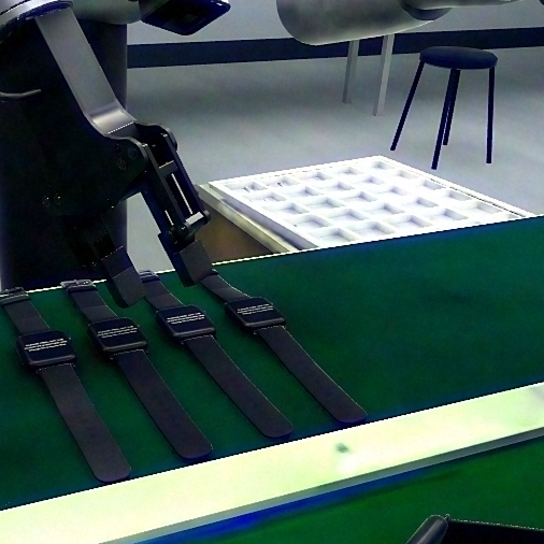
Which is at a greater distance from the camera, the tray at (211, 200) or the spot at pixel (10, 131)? the tray at (211, 200)
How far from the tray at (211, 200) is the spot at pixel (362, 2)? 22.6 in
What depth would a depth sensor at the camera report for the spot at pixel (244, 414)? 19.2 in
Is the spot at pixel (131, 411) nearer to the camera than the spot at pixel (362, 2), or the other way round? the spot at pixel (131, 411)
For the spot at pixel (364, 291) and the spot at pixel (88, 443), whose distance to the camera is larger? the spot at pixel (364, 291)
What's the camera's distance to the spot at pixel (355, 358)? 22.3 in
